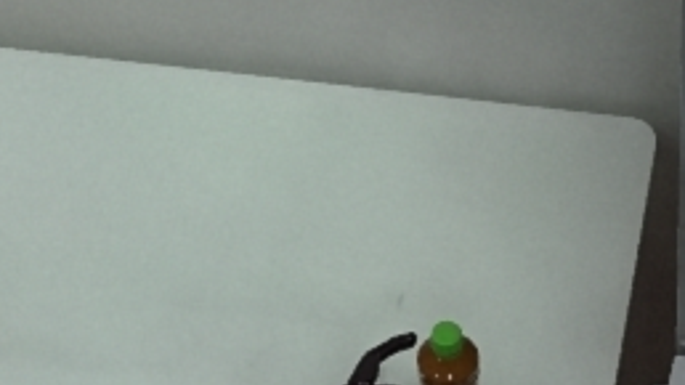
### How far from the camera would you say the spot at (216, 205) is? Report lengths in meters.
4.07 meters

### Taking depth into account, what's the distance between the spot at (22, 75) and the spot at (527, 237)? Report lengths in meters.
0.60 meters

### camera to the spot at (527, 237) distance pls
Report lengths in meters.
4.02 meters

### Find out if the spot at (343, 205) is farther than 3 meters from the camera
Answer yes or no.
Yes

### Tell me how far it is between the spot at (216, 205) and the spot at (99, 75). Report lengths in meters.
0.23 meters

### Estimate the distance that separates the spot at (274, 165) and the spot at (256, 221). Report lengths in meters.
0.08 meters

